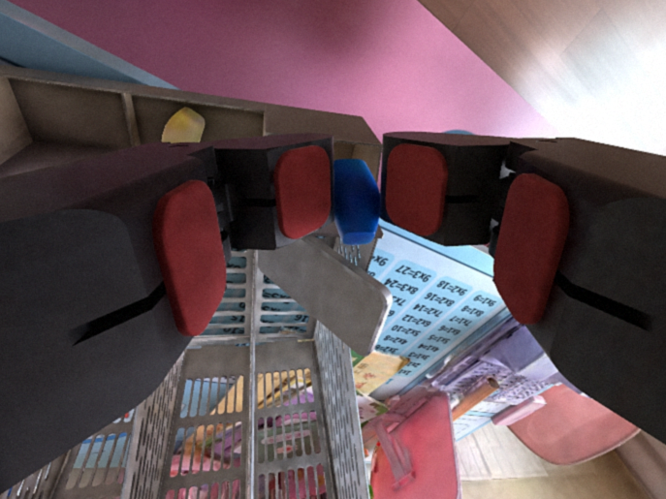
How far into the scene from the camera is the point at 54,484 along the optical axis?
28.1cm

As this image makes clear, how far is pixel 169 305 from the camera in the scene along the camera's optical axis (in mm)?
68

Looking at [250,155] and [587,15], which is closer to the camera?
[250,155]

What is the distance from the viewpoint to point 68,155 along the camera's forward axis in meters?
0.227

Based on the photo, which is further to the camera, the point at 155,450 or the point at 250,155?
the point at 155,450

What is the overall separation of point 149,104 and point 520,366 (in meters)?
0.582

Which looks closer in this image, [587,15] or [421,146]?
[421,146]

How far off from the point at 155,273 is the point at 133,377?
20 mm

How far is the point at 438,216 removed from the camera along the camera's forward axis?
0.119m

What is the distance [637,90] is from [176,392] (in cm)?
167.3

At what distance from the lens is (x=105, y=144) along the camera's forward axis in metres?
0.242

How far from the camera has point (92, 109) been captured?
0.225m

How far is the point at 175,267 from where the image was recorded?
0.066 metres

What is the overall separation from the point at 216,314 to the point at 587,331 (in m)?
0.382

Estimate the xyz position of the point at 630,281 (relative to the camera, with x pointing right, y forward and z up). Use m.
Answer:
(0.050, 0.054, -0.005)

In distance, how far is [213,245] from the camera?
0.279 ft

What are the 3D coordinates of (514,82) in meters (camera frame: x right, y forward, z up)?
(0.602, 1.042, 0.555)
